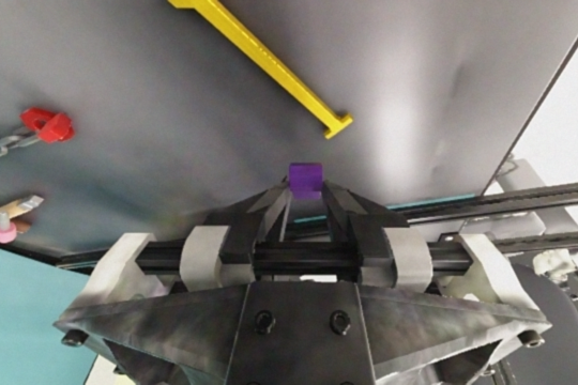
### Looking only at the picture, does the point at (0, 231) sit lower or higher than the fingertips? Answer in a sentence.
The point at (0, 231) is lower in the picture.

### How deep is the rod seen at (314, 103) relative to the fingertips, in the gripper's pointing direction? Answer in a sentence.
Moving straight along its axis, the tool tip reaches the level of the rod seen at (314, 103) after 0.017 meters.

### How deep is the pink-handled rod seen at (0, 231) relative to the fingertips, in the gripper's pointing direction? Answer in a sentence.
Moving straight along its axis, the tool tip reaches the level of the pink-handled rod seen at (0, 231) after 0.050 meters.

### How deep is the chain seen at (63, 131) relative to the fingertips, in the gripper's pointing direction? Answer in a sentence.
Moving straight along its axis, the tool tip reaches the level of the chain seen at (63, 131) after 0.008 meters.

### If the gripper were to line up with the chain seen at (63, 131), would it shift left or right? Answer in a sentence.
With the gripper as reference, the chain seen at (63, 131) sits to the left.

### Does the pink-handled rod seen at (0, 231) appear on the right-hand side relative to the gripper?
no

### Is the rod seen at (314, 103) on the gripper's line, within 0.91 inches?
no

